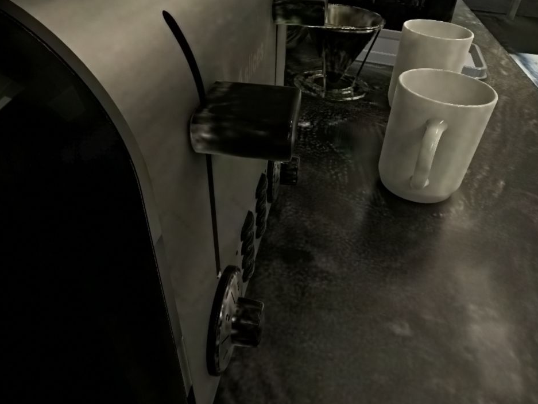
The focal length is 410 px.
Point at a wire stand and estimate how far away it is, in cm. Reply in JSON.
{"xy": [305, 77], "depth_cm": 56.0}
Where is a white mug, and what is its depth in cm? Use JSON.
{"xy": [435, 116], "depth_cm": 30.8}
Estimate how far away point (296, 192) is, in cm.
36.1
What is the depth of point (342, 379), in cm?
23.1
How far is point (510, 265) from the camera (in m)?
0.314
